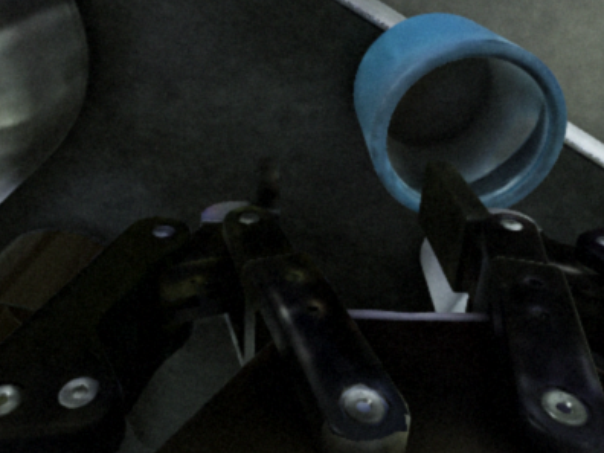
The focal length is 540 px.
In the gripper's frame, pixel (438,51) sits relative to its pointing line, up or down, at 2.8 cm up.
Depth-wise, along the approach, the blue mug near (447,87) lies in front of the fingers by 14.5 cm.
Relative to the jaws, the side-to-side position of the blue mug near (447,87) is 7.6 cm right.
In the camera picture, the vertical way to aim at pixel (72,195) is down.
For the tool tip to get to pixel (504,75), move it 9.4 cm right, 0.5 cm up and 11.8 cm forward.
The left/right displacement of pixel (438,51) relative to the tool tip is 4.4 cm right.
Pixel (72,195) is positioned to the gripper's left.
